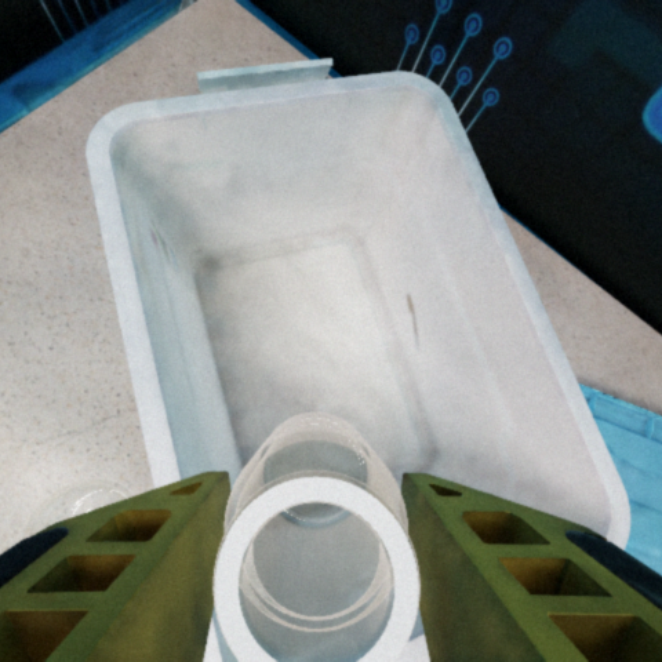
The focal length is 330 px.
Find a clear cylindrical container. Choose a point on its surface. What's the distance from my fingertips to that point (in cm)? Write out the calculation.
Where the fingertips would meet: pixel (315, 491), depth ≈ 8.9 cm
Clear cylindrical container: pixel (295, 512), depth ≈ 12.3 cm
Ahead = object depth - fingertip depth = 12.3 - 8.9 = 3.4 cm
Right of the fingertips ≈ -0.7 cm
Down from the fingertips ≈ 2.5 cm
Straight-line distance = √(ahead² + right² + down²) = √(3.4² + (-0.7)² + 2.5²) = 4.3 cm
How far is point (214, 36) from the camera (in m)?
0.429
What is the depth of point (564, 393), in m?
0.192
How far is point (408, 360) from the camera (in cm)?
34.9
